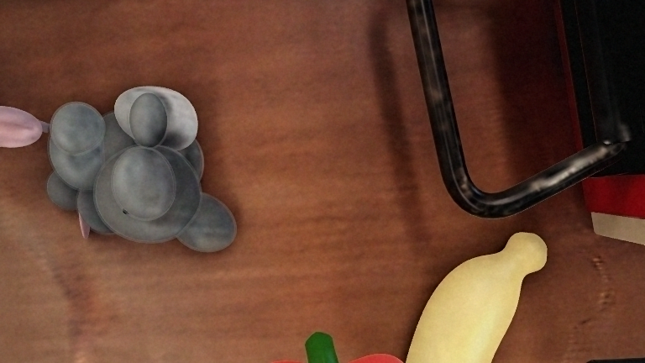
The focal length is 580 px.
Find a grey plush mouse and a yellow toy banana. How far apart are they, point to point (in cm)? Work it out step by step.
Grey plush mouse: pixel (110, 153), depth ≈ 19.1 cm
Yellow toy banana: pixel (464, 307), depth ≈ 19.7 cm
Difference in the image plane ≈ 12.8 cm
Depth difference = 19.7 - 19.1 = 0.6 cm
Total distance = √(difference in the image plane² + depth difference²) = √(12.8² + 0.6²) = 12.8 cm
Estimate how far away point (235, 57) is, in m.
0.22
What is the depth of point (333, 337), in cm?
22.1
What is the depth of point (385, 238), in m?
0.22
